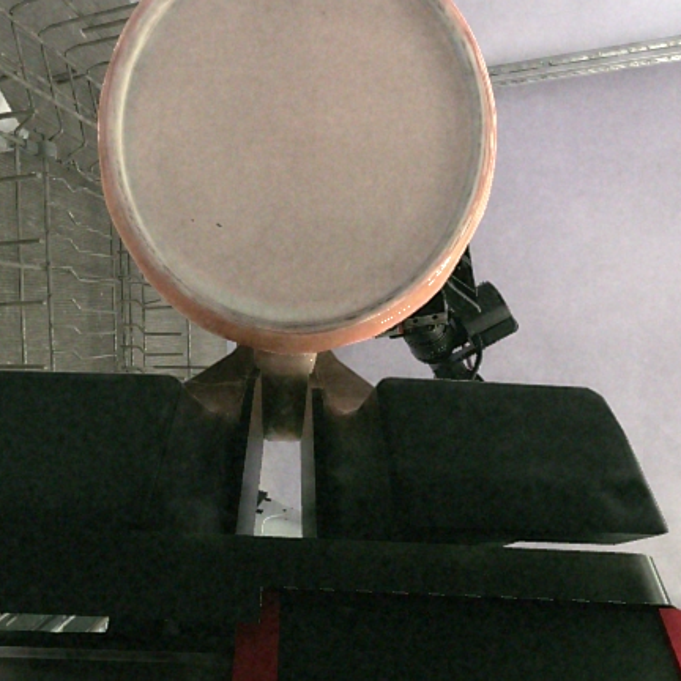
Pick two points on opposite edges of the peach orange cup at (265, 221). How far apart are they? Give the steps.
Real size: about 7.1 cm
Endpoints: (113, 221), (478, 221)
Size in the image = 478 - 113 = 365 px
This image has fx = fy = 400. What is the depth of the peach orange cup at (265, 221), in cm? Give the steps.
Depth = focal length * real size / size in the image = 400 * 7.1 / 365 = 7.8 cm
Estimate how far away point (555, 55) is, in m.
0.73
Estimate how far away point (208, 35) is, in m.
0.07
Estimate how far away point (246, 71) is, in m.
0.07
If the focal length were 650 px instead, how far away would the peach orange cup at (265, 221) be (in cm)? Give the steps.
Depth = focal length * real size / size in the image = 650 * 7.1 / 365 = 12.6 cm
